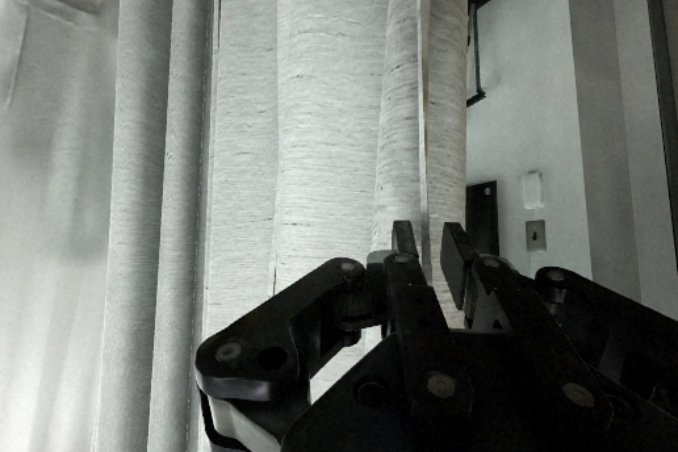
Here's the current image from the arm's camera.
> what's the in-plane offset to the spot at pixel column 397, row 7 from the tool tip's line
A: left 0 inches, up 4 inches B: left 0 inches, down 4 inches
A
> Quick one: lateral offset from the jaws to the spot at pixel column 284, row 184?
A: right 4 inches B: left 4 inches
B
> Does the extended centerline of the gripper come within 0.81 inches of the spot at pixel column 415, row 153?
A: Yes B: No
B
> How far does the arm still need to advance before the fingertips are even with the spot at pixel column 284, row 184?
A: 8 inches B: 6 inches
A
